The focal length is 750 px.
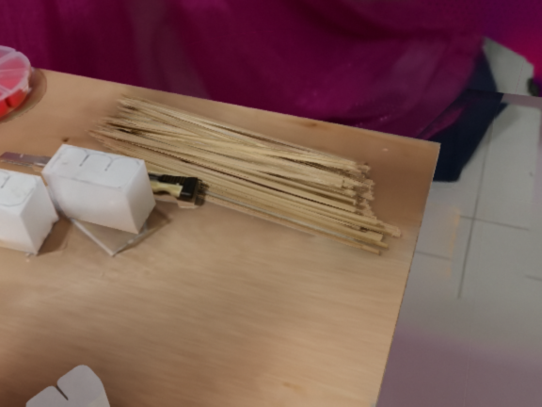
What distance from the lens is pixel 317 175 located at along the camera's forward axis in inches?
25.88

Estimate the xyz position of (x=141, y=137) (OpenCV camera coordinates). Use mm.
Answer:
(-124, -64, 714)

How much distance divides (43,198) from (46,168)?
0.99 inches

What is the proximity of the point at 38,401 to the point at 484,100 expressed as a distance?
1.550 meters

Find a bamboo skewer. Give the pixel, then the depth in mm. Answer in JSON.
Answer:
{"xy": [225, 145], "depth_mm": 692}

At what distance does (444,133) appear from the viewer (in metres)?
1.738

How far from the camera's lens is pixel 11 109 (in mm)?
744

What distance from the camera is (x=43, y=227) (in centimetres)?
62.1

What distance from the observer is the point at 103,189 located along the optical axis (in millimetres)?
598

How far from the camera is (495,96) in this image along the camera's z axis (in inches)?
72.07

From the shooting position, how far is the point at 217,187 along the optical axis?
664 mm

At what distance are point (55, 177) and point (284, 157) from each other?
0.670 feet

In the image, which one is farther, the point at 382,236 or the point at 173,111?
the point at 173,111

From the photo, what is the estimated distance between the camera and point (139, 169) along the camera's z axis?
615 millimetres

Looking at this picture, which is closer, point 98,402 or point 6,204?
point 98,402

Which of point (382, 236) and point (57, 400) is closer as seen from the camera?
point (57, 400)

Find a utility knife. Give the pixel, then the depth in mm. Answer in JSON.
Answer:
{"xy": [180, 193], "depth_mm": 645}

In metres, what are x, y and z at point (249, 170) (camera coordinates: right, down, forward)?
(-0.019, -0.029, 0.674)

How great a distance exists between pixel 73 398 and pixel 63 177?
202 mm
